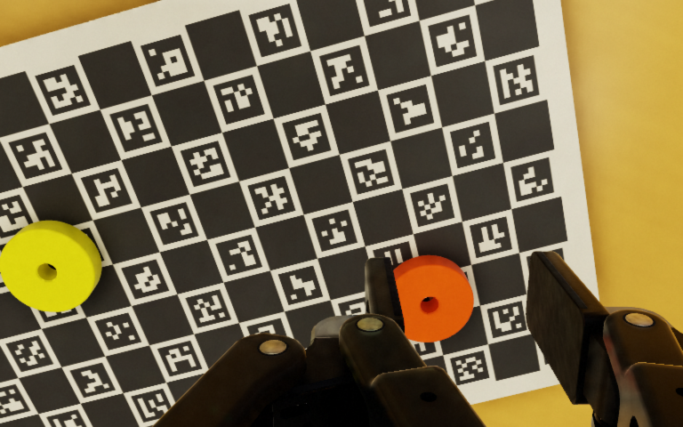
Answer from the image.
- The point at (592, 197) sits on which side of the fingers, left or right?
A) left
B) right
- B)
- What's the left/right, up/down, in/out move that gets the jaws onto the point at (524, 116)?
A) 3.9 cm left / 3.0 cm down / 8.5 cm forward
B) 3.9 cm left / 3.0 cm up / 8.5 cm forward
C) 3.9 cm right / 3.0 cm up / 8.5 cm forward
D) 3.9 cm right / 3.0 cm down / 8.5 cm forward
- C)
- Relative to my fingertips, how far to the side is the point at (232, 255)?
A) 7.4 cm right
B) 7.4 cm left
- B)
- Along the gripper's pointing direction, how far is the fingertip plane from the point at (592, 197)?
A) 9.8 cm
B) 21.3 cm
- A)
- Distance of the point at (232, 255) from the lens?
A) 26.0 cm
B) 41.8 cm
- A)
